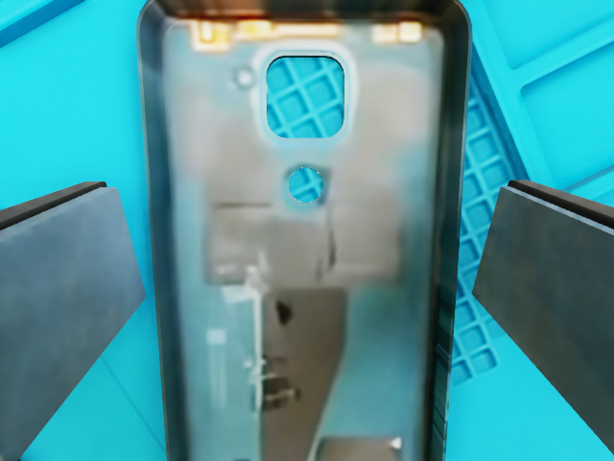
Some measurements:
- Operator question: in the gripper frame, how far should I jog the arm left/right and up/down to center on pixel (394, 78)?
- Right by 2.2 cm / up by 3.6 cm.
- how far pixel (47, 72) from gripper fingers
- 7.9 cm.
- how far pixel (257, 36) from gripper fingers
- 5.3 cm.
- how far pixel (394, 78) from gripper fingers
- 4.8 cm.
